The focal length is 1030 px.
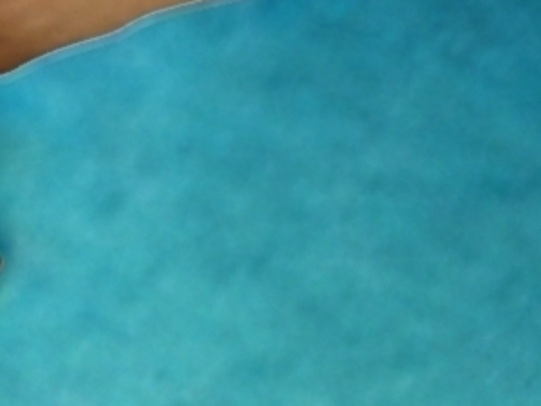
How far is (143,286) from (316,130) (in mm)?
42

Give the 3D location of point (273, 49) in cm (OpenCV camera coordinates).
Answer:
(0.0, -2.8, 18.7)

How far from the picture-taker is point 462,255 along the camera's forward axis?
0.610 feet

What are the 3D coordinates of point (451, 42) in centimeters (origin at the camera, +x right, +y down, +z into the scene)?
(3.3, -2.9, 18.8)

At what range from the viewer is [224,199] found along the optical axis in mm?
185

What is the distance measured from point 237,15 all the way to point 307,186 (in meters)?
0.034

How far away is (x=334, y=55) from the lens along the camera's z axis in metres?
0.187

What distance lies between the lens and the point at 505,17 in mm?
189

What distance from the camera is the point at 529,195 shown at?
187 millimetres

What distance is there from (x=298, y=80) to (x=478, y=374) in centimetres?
6.2

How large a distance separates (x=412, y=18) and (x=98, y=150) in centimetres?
6.2

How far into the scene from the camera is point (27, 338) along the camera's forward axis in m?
0.182

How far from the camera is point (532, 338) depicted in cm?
18.6

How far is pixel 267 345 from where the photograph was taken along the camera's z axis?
18.4 cm

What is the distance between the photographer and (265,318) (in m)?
0.184

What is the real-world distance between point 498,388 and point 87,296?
0.075 meters

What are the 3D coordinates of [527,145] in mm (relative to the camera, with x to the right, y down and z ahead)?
(47, -11, 188)

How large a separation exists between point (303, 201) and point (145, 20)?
0.142 feet
